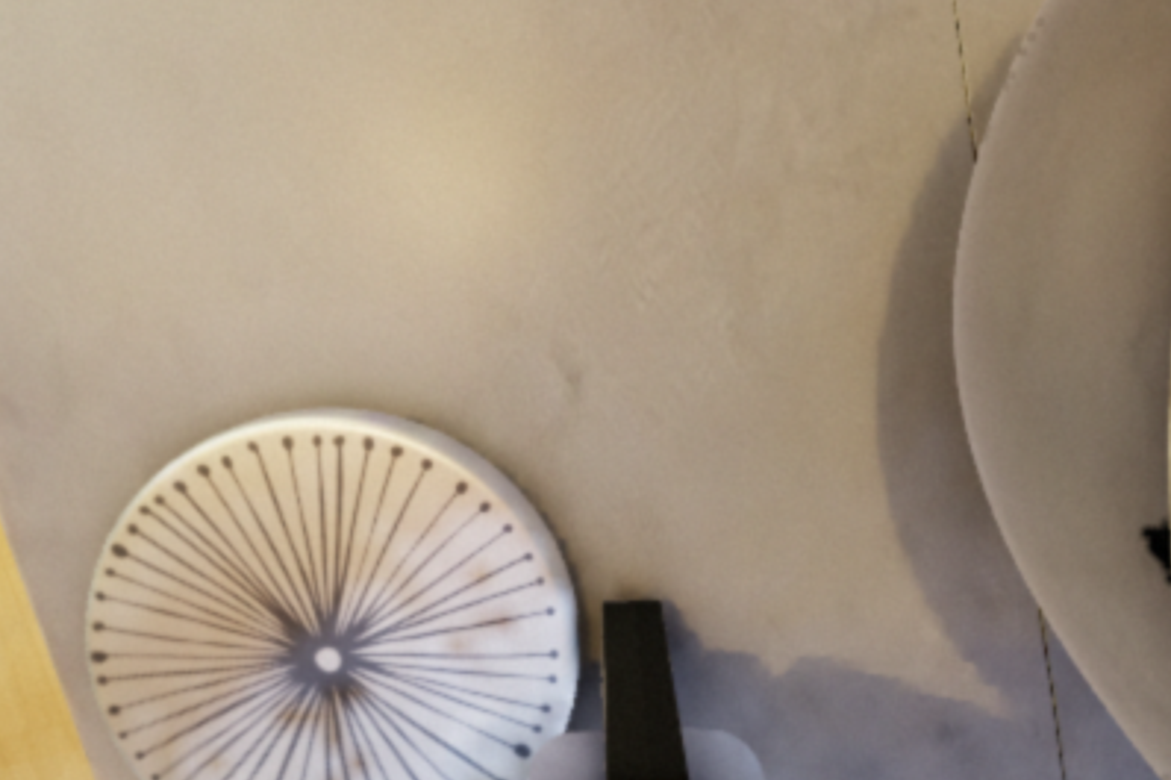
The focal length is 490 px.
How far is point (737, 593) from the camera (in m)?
0.110
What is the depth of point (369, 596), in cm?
10.1
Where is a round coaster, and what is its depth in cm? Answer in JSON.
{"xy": [248, 613], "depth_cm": 10.2}
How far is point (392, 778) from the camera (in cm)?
10.6
